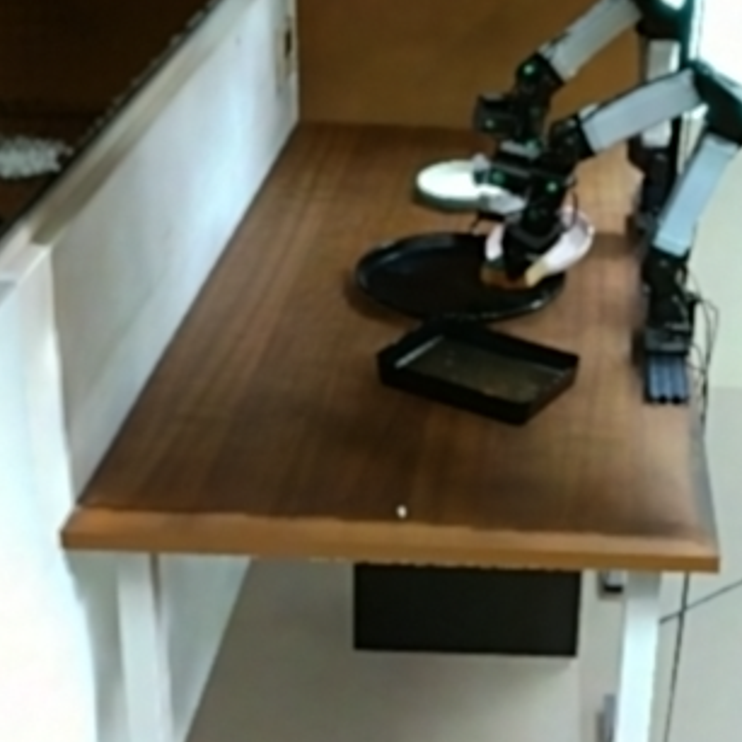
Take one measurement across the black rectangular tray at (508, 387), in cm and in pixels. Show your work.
Real size ≈ 27.8 cm
Opposite edges: (389, 344), (562, 395)
Size in the image = √((562 − 389)² + (395 − 344)²) = 180 px
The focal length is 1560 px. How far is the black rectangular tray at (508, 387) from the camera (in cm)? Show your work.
Distance from the camera = focal length × real size ÷ size in the image = 1560 × 27.8 ÷ 180 = 240.9 cm
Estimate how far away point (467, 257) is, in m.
2.768
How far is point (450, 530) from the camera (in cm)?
196.3
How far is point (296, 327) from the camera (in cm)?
247.4
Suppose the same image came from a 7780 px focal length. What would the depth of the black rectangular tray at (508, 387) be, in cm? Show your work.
Distance from the camera = focal length × real size ÷ size in the image = 7780 × 27.8 ÷ 180 = 1201.6 cm
